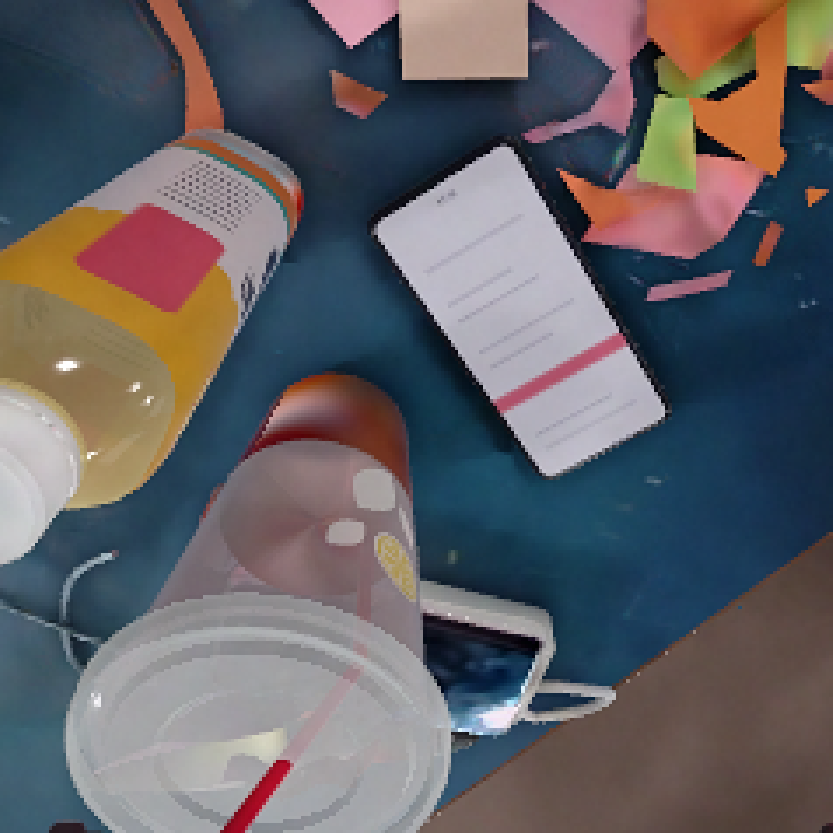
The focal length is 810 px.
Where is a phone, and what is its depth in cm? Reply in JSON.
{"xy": [586, 404], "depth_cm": 38.3}
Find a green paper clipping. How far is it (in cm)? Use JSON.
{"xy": [666, 145], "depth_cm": 33.6}
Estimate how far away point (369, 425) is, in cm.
34.3
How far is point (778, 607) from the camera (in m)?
1.42
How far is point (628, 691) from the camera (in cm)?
150.2
